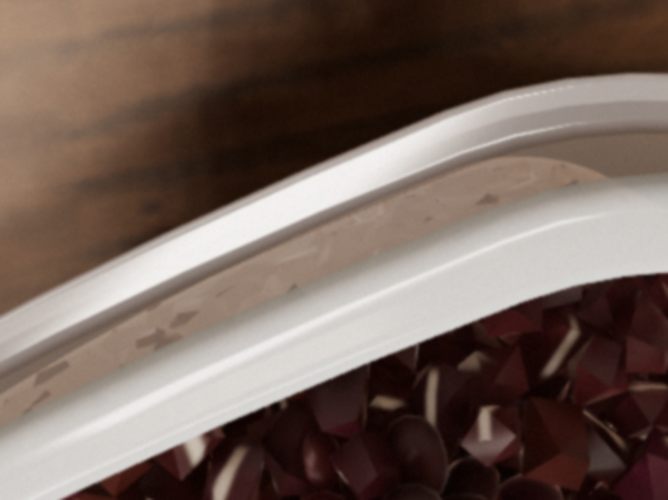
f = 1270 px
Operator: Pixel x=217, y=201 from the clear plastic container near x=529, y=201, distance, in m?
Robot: 0.081 m
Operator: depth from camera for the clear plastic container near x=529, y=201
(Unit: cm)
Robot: 7.8 cm
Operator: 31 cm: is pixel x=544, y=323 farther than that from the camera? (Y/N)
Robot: N
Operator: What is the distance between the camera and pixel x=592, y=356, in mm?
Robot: 122 mm
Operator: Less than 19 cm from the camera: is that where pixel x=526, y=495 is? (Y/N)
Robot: Y
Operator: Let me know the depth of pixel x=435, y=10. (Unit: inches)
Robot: 5.8 in
